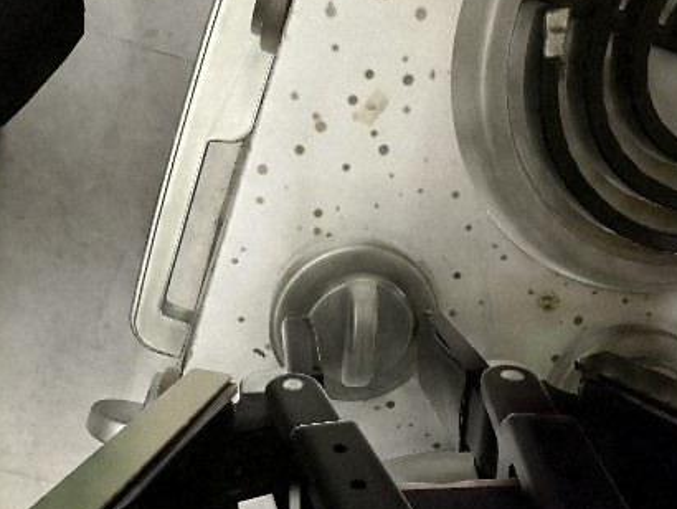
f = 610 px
Q1. Of the surface at (x=162, y=212) and the hob knob @ (x=347, y=314), which has the smaller depth?
A1. Pretty sure it's the hob knob @ (x=347, y=314).

Q2. Range to the surface at (x=638, y=258)?
A2. The surface at (x=638, y=258) sits about 0.188 metres away.

Q3. Along the viewing direction, how far away is the surface at (x=643, y=275)?
A3. Close to 0.188 metres.

Q4. What's the camera's distance to the surface at (x=555, y=19)?
A4. It's about 0.156 metres away.

Q5. How far does the camera sit from the surface at (x=428, y=230)?
A5. Close to 0.188 metres.

Q6. From this vantage point, how far off is the surface at (x=492, y=285)?
A6. It's 0.196 metres away.

